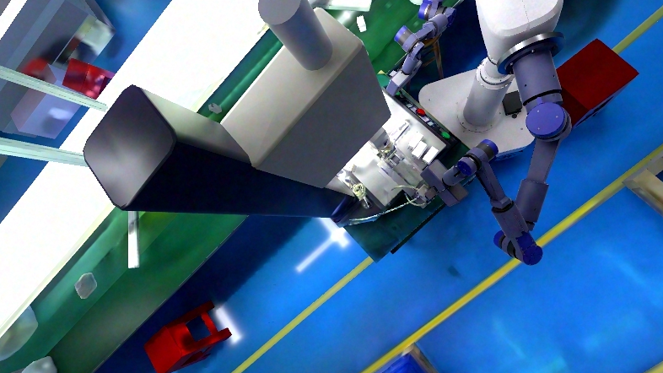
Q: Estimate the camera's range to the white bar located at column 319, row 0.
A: 1.64m
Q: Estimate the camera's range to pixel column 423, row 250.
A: 2.05m
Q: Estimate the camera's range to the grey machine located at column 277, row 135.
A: 0.55m
